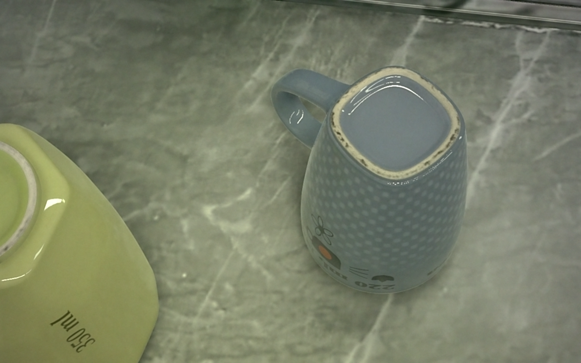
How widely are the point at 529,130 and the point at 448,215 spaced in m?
0.099

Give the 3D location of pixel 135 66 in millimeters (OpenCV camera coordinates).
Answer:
(-76, -56, 425)

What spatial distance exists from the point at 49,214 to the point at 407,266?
144 mm

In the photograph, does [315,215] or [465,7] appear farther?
[465,7]

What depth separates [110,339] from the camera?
32.0cm

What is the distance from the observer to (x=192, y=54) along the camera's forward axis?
0.427 meters

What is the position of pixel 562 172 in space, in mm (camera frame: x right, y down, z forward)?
(123, -4, 394)

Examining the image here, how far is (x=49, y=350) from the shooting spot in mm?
294

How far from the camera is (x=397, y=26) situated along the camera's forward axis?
1.414 ft

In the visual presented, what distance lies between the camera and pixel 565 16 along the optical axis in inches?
16.86

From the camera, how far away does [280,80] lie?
1.180ft

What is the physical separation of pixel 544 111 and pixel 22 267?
254 mm

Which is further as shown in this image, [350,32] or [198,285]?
[350,32]

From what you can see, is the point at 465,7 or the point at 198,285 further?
the point at 465,7

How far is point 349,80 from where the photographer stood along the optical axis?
1.371 feet

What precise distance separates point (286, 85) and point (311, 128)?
3.4 centimetres

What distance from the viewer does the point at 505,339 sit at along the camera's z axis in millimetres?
362
